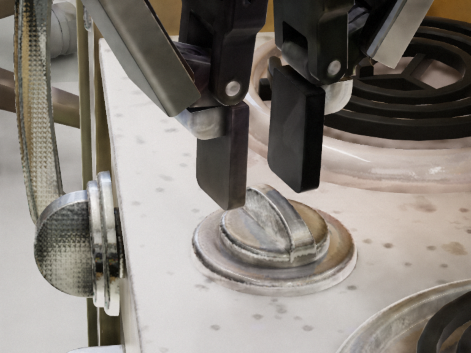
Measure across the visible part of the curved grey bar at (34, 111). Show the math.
Physical span ≈ 1.7 cm
Edges: (16, 113), (53, 110)
Span in pixels = √((53 − 16)² + (113 − 110)²) = 37 px
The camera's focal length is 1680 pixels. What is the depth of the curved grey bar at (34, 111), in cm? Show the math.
Depth = focal length × physical span / span in pixels = 1680 × 1.7 / 37 = 77.2 cm
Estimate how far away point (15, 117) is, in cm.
190.9
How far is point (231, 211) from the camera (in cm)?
54.6
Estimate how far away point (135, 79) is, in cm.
49.6
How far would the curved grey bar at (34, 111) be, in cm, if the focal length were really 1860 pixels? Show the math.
Depth = focal length × physical span / span in pixels = 1860 × 1.7 / 37 = 85.5 cm
